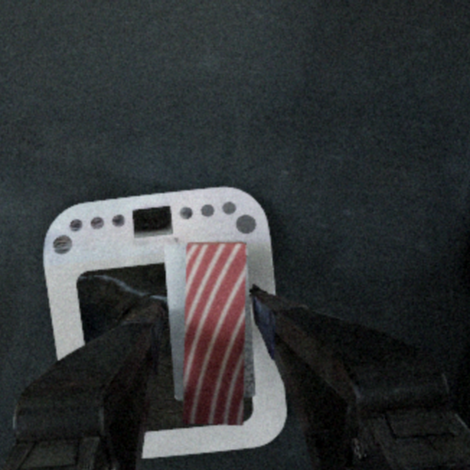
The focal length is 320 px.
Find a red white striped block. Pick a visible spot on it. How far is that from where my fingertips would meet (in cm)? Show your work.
Where the fingertips would meet: at (208, 302), depth ≈ 15.0 cm
Red white striped block: at (224, 384), depth ≈ 13.2 cm
Forward = object depth - fingertip depth = 13.2 - 15.0 = -1.8 cm
Right of the fingertips ≈ 0.5 cm
Down from the fingertips ≈ 3.1 cm
Straight-line distance = √(forward² + right² + down²) = √((-1.8)² + 0.5² + 3.1²) = 3.6 cm
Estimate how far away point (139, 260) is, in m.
0.22
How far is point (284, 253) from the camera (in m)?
0.25
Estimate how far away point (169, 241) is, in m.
0.22
